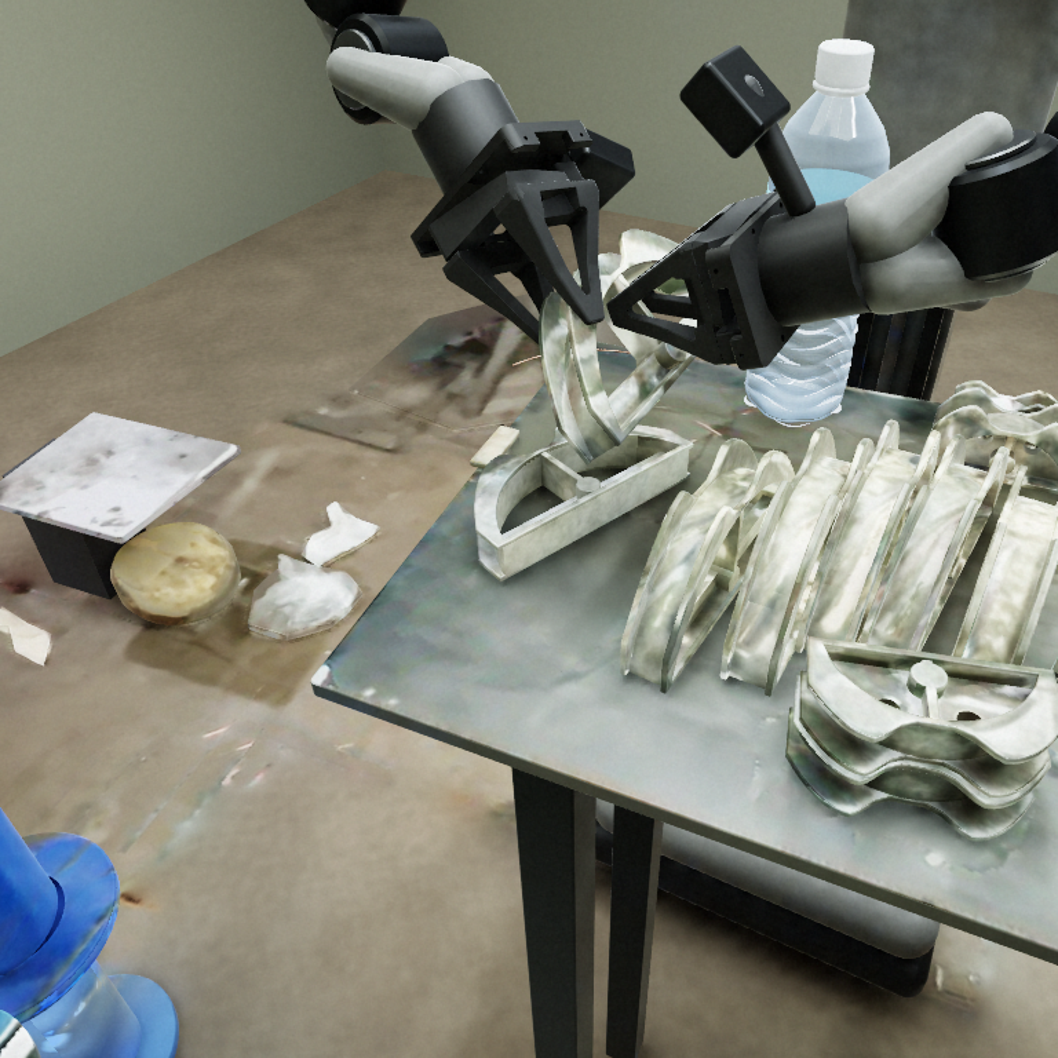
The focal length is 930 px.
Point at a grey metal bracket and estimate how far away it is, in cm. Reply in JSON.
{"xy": [977, 714], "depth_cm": 44.4}
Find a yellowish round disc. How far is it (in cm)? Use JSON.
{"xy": [177, 561], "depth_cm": 189.4}
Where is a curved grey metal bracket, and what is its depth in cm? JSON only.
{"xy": [690, 595], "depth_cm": 49.9}
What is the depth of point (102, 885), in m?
1.069
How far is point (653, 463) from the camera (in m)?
0.641
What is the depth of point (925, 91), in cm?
75.7
